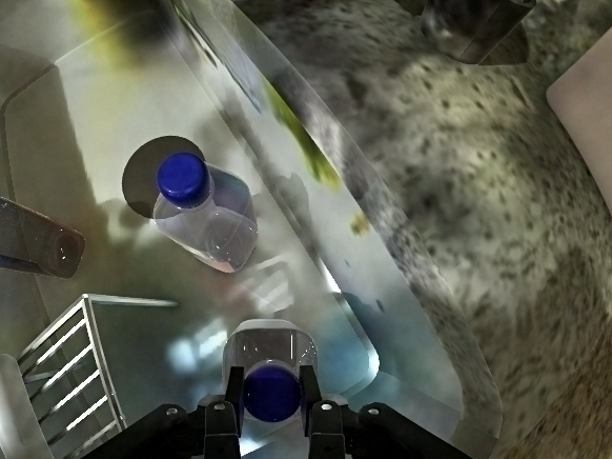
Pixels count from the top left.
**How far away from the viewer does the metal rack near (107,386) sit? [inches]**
I'd estimate 5 in.

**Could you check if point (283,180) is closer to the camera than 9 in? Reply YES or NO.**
NO

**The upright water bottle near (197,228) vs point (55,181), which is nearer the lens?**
The upright water bottle near (197,228) is closer.

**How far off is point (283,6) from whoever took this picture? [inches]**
6 in or so.

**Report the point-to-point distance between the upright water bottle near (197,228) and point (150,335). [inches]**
Best guess: 7 in.

